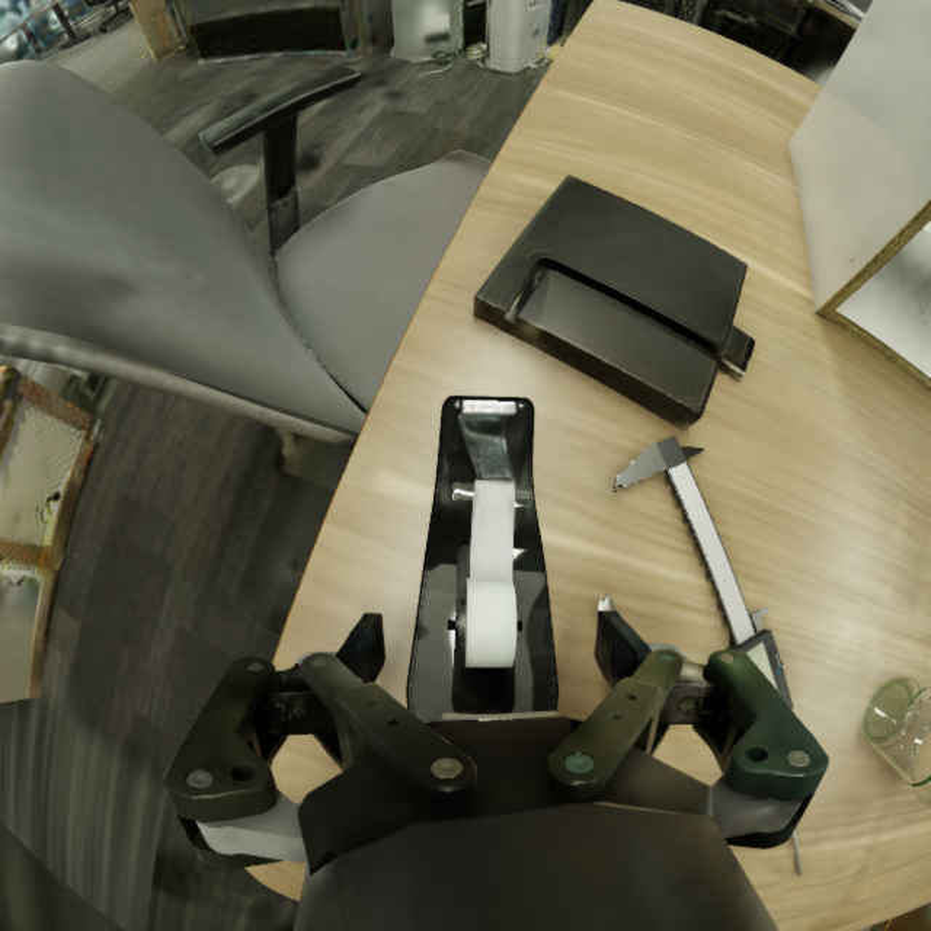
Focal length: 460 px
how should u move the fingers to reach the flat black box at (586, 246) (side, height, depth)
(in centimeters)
right 7.2, then up 19.6, then forward 12.5

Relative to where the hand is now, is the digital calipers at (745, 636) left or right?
right

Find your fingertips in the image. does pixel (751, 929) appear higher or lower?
lower

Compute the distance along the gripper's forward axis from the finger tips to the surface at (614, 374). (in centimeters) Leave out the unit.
9.5

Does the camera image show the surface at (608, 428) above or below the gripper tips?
above

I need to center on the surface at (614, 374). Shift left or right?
right

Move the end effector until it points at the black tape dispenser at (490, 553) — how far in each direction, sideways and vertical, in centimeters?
right 0.2, then up 2.2

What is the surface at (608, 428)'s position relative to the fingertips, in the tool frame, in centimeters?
right 7.7, then up 7.4, then forward 10.1

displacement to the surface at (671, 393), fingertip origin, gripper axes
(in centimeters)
right 11.0, then up 9.5, then forward 8.2

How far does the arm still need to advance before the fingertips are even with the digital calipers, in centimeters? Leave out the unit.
4.7

